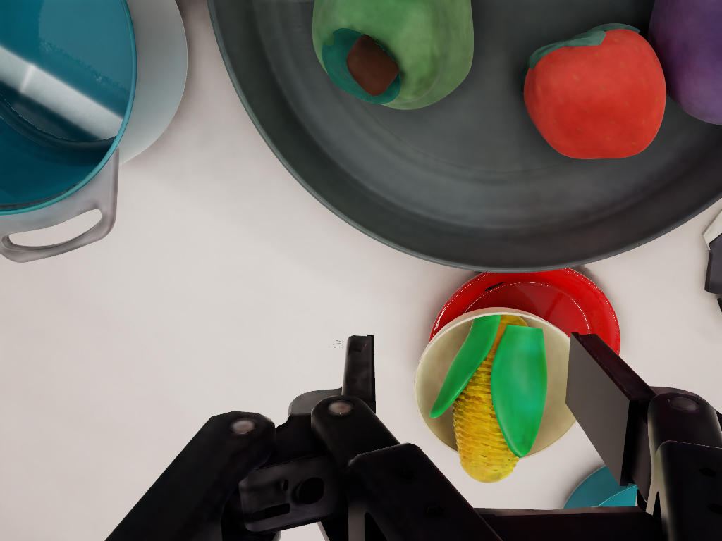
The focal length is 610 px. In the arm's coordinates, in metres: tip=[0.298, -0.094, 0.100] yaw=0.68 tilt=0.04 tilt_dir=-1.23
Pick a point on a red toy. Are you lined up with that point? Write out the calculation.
Red toy: at (598, 69)
Going straight down, the gripper lands at: (431, 250)
Offset right in the image ≈ 0.057 m
Offset up in the image ≈ 0.075 m
Image right, in the arm's axes = (cos(yaw), sin(yaw)) = (cos(0.68), sin(0.68)) = (0.778, 0.629)
Image up, in the arm's axes = (-sin(yaw), cos(yaw)) = (-0.629, 0.778)
Move = offset right × image right + offset up × image up = 0.057 × (0.778, 0.629) + 0.075 × (-0.629, 0.778) = (-0.003, 0.094) m
Target = tip + move = (0.298, -0.094) + (-0.003, 0.094) = (0.295, 0.000) m
Length of the move = √((-0.003)² + 0.094²) = 0.094 m
Lined up (within 0.02 m)? 0.094 ≥ 0.02, so no
